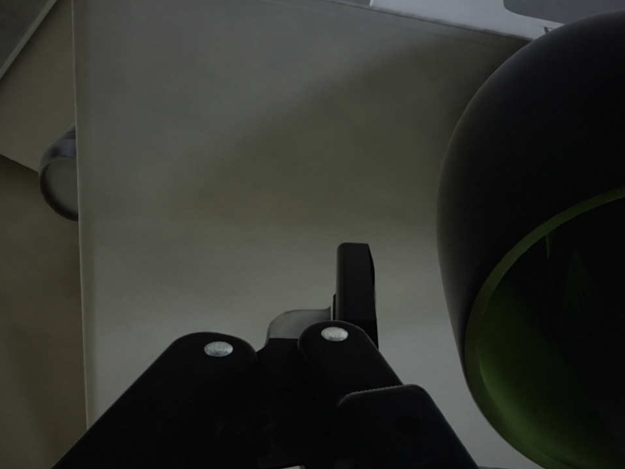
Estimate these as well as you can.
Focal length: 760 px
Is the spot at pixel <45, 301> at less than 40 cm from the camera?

No

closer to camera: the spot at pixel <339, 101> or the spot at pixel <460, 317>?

When the spot at pixel <339, 101> and the spot at pixel <460, 317> are compared by distance to the camera, the closer is the spot at pixel <460, 317>.

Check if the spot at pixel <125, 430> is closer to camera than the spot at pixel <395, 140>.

Yes

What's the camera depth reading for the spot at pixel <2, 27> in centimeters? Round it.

The spot at pixel <2, 27> appears at a camera distance of 58 cm.

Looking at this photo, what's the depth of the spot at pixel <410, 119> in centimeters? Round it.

The spot at pixel <410, 119> has a depth from the camera of 26 cm.

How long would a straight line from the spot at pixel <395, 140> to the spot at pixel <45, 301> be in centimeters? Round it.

In the real scene, the spot at pixel <395, 140> and the spot at pixel <45, 301> are separated by 42 cm, point to point.

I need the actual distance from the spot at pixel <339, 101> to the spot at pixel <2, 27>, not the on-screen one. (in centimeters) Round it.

A straight line from the spot at pixel <339, 101> to the spot at pixel <2, 27> would be 42 cm long.

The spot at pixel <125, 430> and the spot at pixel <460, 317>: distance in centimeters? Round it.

The distance from the spot at pixel <125, 430> to the spot at pixel <460, 317> is 9 cm.

